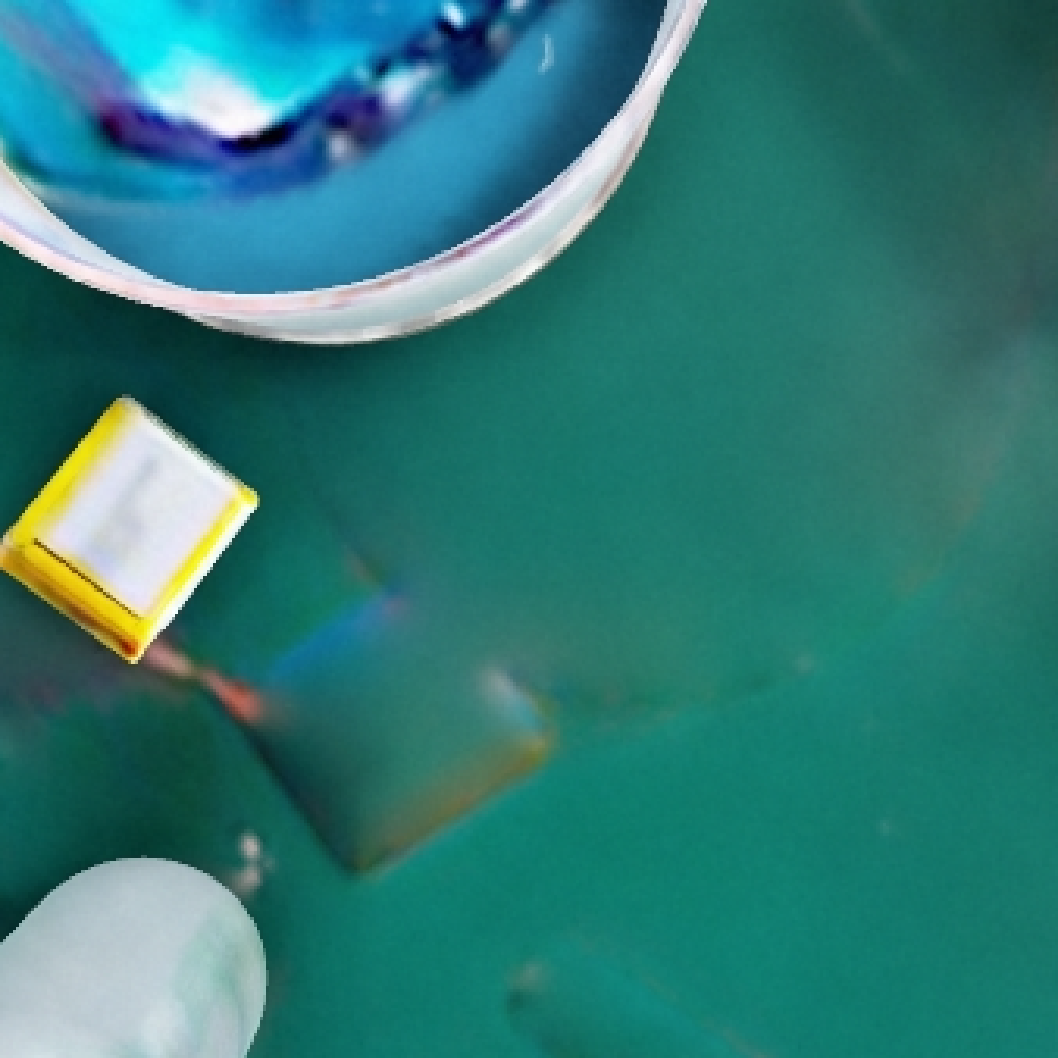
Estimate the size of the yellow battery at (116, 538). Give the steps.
Physical size ~ 2.8 cm
Opposite edges: (60, 613), (190, 443)
Size in pixels = sqrt((190 - 60)**2 + (613 - 443)**2) = 214 px
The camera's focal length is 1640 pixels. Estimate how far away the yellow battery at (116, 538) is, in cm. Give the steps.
Distance from the camera = focal length * physical size / size in pixels = 1640 * 2.8 / 214 = 21.5 cm
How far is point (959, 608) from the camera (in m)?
0.219
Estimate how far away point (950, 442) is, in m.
0.216
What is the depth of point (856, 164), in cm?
21.1
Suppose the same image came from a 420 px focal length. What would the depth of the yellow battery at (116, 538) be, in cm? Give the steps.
Distance from the camera = focal length * physical size / size in pixels = 420 * 2.8 / 214 = 5.5 cm
